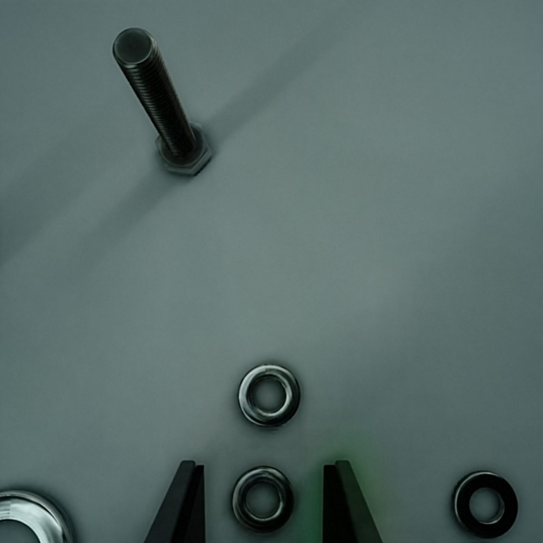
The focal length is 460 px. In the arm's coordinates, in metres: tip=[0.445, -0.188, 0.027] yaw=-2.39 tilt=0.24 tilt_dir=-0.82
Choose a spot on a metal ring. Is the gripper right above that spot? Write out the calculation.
Metal ring: at (279, 483)
Where the gripper would land: (266, 488)
Gap right in the image ≈ 0.003 m
Gap up in the image ≈ 0.002 m
Image right, in the arm's axes = (cos(yaw), sin(yaw)) = (cos(-2.39), sin(-2.39)) = (-0.731, -0.683)
Image up, in the arm's axes = (-sin(yaw), cos(yaw)) = (0.683, -0.731)
Move = gap right * image right + gap up * image up = 0.003 * (-0.731, -0.683) + 0.002 * (0.683, -0.731) = (-0.001, -0.004) m
Goal = tip + move = (0.445, -0.188) + (-0.001, -0.004) = (0.444, -0.192) m
Length of the move = sqrt((-0.001)^2 + (-0.004)^2) = 0.004 m
Lined up (within 0.02 m)? 0.004 < 0.02, so yes
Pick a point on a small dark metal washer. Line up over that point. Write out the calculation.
Small dark metal washer: at (464, 485)
Where the gripper would land: (266, 488)
Gap right in the image ≈ 0.061 m
Gap up in the image ≈ 0.002 m
Image right, in the arm's axes = (cos(yaw), sin(yaw)) = (cos(-2.39), sin(-2.39)) = (-0.731, -0.683)
Image up, in the arm's axes = (-sin(yaw), cos(yaw)) = (0.683, -0.731)
Move = gap right * image right + gap up * image up = 0.061 * (-0.731, -0.683) + 0.002 * (0.683, -0.731) = (-0.043, -0.043) m
Goal = tip + move = (0.445, -0.188) + (-0.043, -0.043) = (0.402, -0.231) m
Length of the move = sqrt((-0.043)^2 + (-0.043)^2) = 0.061 m
Already lined up (within 0.02 m)? 0.061 >= 0.02, so no
